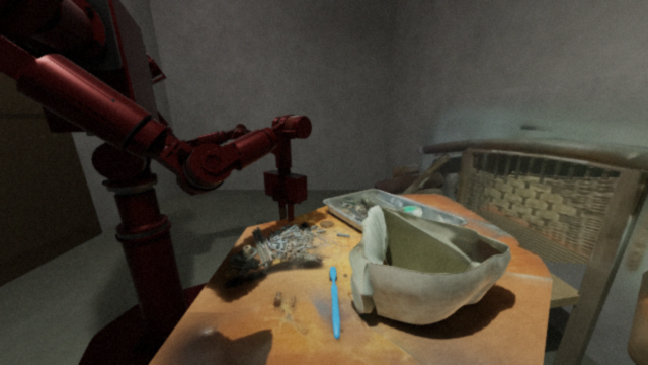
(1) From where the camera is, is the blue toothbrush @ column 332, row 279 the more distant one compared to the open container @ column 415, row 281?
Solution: yes
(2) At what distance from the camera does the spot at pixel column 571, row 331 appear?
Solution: 913 mm
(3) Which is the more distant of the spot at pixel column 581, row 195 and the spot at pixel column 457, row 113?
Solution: the spot at pixel column 457, row 113
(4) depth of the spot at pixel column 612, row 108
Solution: 931 mm
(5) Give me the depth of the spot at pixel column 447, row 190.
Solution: 1963 mm
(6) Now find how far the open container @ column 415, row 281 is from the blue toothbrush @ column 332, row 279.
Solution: 207 mm
